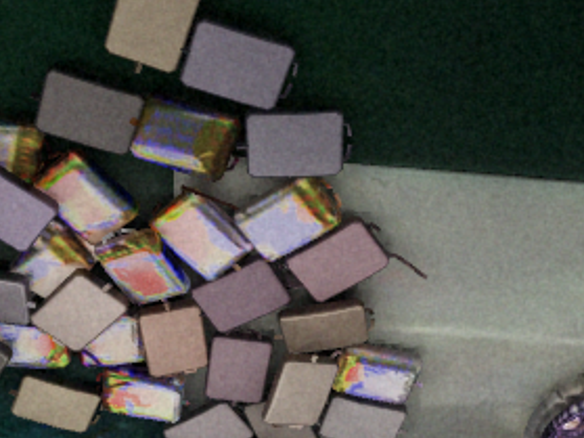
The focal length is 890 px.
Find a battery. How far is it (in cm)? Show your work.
Position in the image: (300, 216)
Opposite edges: (249, 238), (326, 194)
Span in pixels = √((326 - 249)² + (238 - 194)²) = 89 px
Physical span ≈ 2.3 cm
Depth = focal length · physical span / span in pixels = 890 · 2.3 / 89 = 23.0 cm
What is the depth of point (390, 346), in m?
0.26
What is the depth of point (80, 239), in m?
0.23
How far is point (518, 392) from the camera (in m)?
0.27
